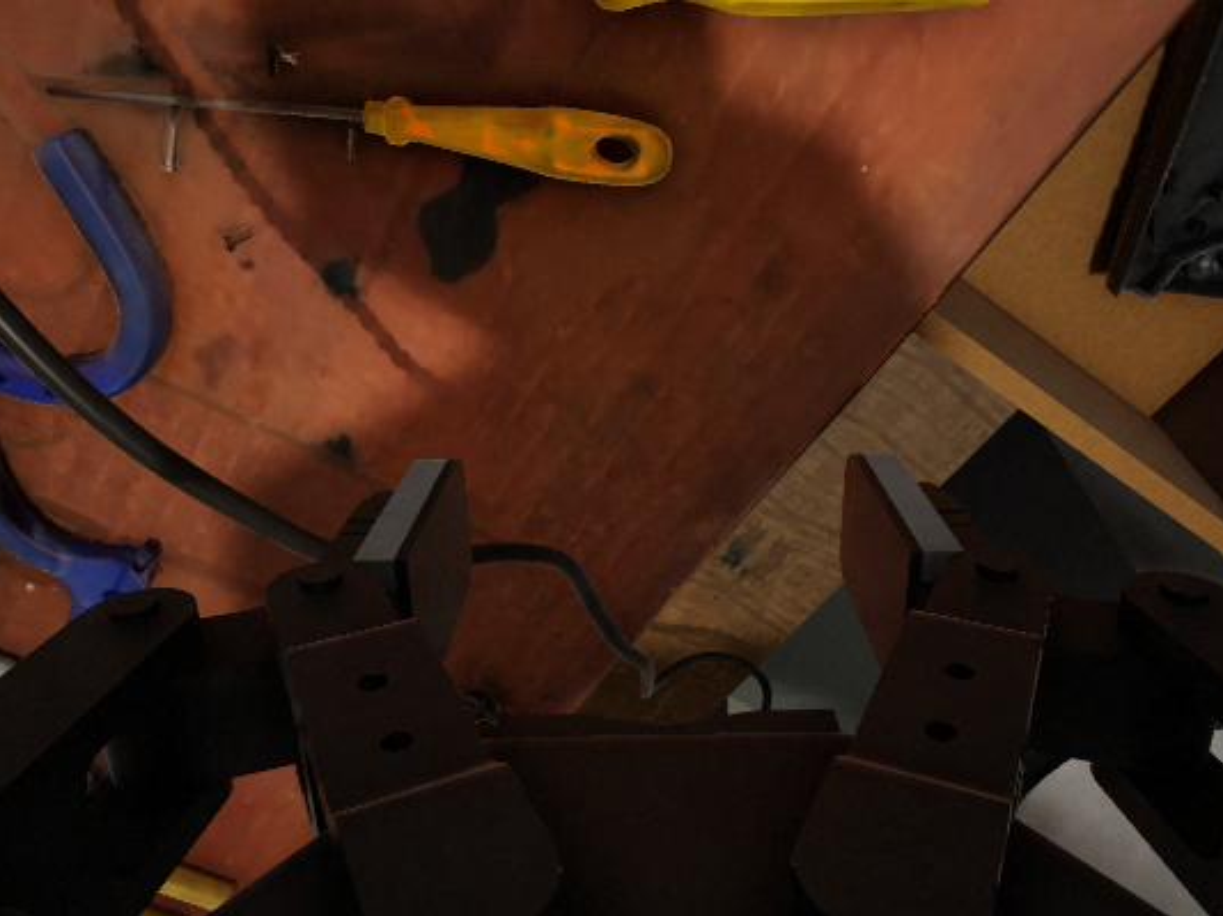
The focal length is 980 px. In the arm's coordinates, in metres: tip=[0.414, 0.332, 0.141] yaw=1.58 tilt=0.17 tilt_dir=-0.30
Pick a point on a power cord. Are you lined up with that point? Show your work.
Power cord: at (95, 402)
Going straight down, the gripper lands at: (675, 210)
Offset right in the image ≈ -0.093 m
Offset up in the image ≈ 0.013 m, ignoring height (the point only appears below the landing spot because of the viewpoint)
Image right, in the arm's axes = (cos(yaw), sin(yaw)) = (cos(1.58), sin(1.58)) = (-0.009, 1.000)
Image up, in the arm's axes = (-sin(yaw), cos(yaw)) = (-1.000, -0.009)
Move = offset right * image right + offset up * image up = -0.093 * (-0.009, 1.000) + 0.013 * (-1.000, -0.009) = (-0.012, -0.093) m
New position = tip + move = (0.414, 0.332) + (-0.012, -0.093) = (0.402, 0.239) m
Length of the move = sqrt((-0.012)^2 + (-0.093)^2) = 0.094 m
Lined up (within 0.02 m)? 0.094 >= 0.02, so no
